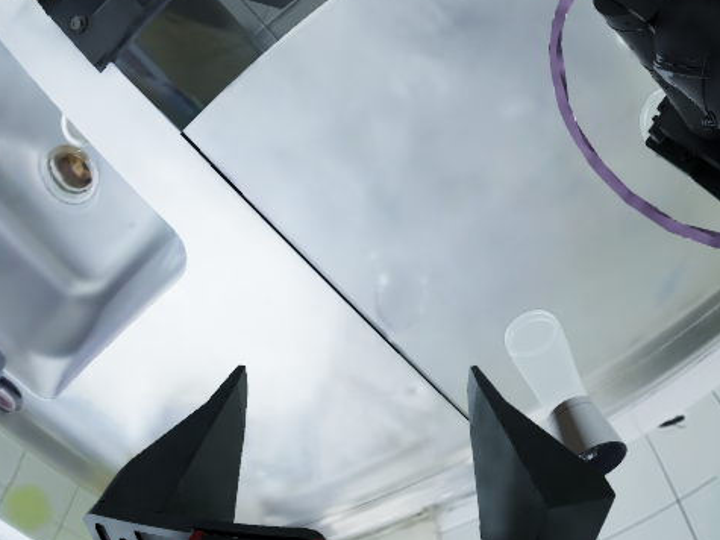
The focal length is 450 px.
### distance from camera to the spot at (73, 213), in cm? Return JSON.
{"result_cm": 57.0}

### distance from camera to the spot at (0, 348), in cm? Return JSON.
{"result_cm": 48.2}

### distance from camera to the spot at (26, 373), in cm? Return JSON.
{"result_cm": 50.2}

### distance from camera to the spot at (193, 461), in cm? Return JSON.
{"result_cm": 11.0}

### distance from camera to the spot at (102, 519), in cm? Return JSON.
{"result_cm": 8.4}

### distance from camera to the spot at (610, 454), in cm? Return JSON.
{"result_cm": 31.7}

